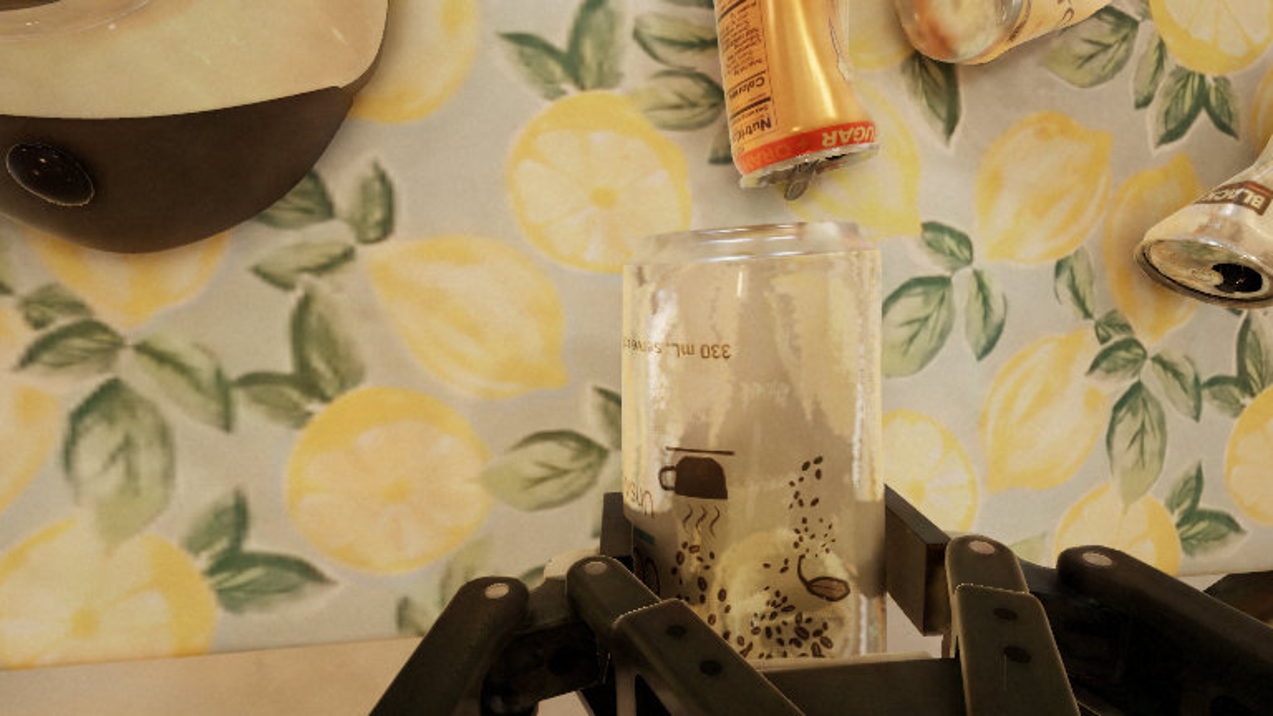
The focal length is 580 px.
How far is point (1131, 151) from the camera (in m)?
0.286
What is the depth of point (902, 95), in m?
0.263
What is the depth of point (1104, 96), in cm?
28.2
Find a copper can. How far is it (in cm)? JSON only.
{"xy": [796, 55], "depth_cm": 19.6}
